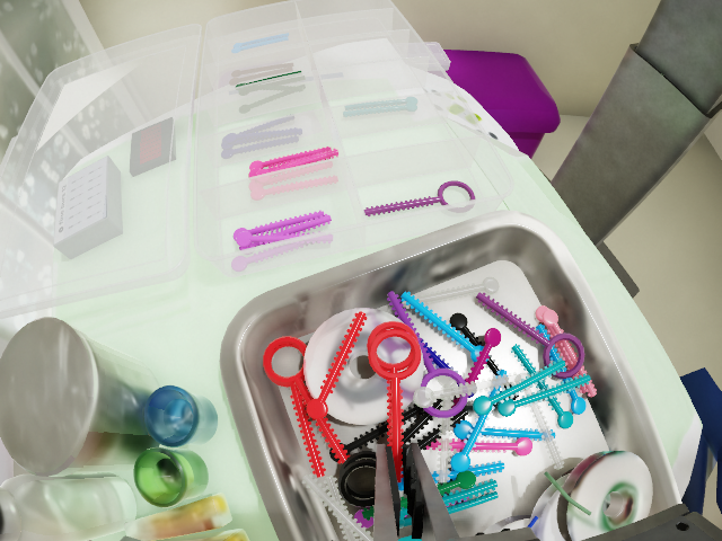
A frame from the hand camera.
<question>Work out whether the green ligature stick located at (465, 478) or point (709, 53) is the more distant one.</question>
<answer>That's point (709, 53).</answer>
<question>closer to camera: point (430, 321) or the red ring ligature stick located at (398, 470)?</question>
<answer>The red ring ligature stick located at (398, 470), by the look of it.</answer>
<question>I want to know how far point (631, 178) is from the camera. Roughly is fine.</question>
<answer>Close to 46 centimetres.</answer>
<question>How far into the scene is point (626, 500), counting from the camera? Roughly is fine.</question>
<answer>About 13 centimetres.</answer>
<question>Let me know the depth of point (200, 477). Roughly is fine.</question>
<answer>16 centimetres from the camera.</answer>
